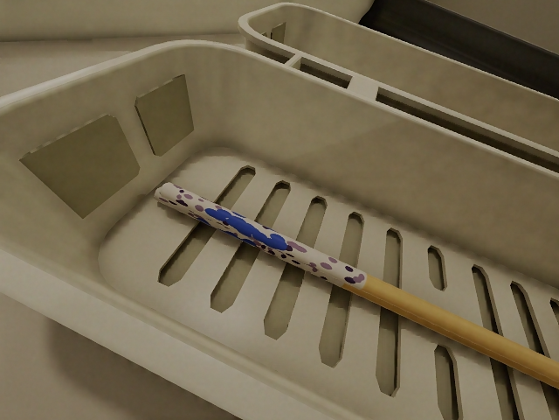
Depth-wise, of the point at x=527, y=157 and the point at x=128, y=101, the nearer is the point at x=128, y=101.
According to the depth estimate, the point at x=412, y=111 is 9.9 centimeters from the camera.
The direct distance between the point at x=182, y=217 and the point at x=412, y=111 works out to 10.9 centimeters.
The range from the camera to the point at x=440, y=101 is 16.4 centimeters.
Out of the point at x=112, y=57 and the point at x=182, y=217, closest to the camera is the point at x=182, y=217.
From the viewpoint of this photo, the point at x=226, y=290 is 7.7 centimeters away.
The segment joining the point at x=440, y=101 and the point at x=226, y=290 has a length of 19.7 centimeters.
